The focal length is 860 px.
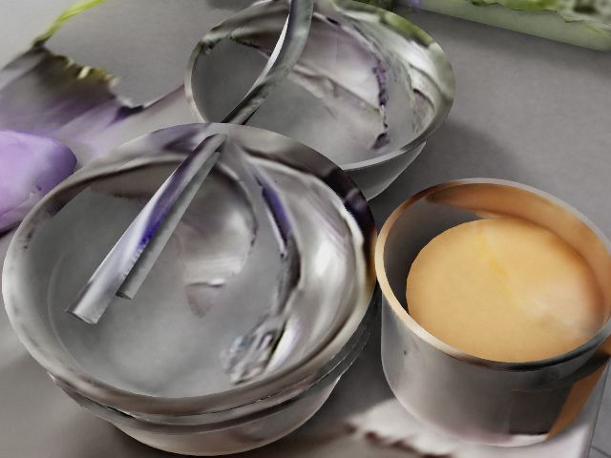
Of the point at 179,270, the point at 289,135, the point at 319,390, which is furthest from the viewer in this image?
the point at 289,135

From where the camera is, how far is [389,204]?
70.6 centimetres

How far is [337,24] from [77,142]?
0.251 meters

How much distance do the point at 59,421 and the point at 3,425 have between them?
37 mm

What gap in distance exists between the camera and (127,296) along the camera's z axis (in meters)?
0.526

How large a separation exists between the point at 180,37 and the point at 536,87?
352 millimetres

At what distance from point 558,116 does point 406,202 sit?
0.942 feet

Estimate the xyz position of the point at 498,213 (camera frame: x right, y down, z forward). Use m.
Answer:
(0.132, -0.011, 0.585)

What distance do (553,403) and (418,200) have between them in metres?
0.152

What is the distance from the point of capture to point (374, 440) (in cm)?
56.4

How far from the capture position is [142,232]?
544 mm

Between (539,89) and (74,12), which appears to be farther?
(74,12)

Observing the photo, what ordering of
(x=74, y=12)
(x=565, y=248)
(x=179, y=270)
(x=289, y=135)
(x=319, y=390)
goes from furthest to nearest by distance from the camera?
(x=74, y=12) → (x=289, y=135) → (x=179, y=270) → (x=565, y=248) → (x=319, y=390)

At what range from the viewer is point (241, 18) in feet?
2.387

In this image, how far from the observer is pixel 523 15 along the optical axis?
843 mm

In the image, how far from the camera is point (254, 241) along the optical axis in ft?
2.015

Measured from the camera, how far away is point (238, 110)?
61.9 centimetres

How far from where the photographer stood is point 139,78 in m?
0.822

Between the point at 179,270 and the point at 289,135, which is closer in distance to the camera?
the point at 179,270

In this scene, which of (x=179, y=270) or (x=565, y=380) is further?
(x=179, y=270)

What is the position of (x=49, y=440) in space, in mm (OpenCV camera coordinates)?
(-168, 139, 568)

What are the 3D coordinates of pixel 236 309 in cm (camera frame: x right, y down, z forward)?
(-4.7, 5.5, 58.6)

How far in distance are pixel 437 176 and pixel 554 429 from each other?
0.254 metres
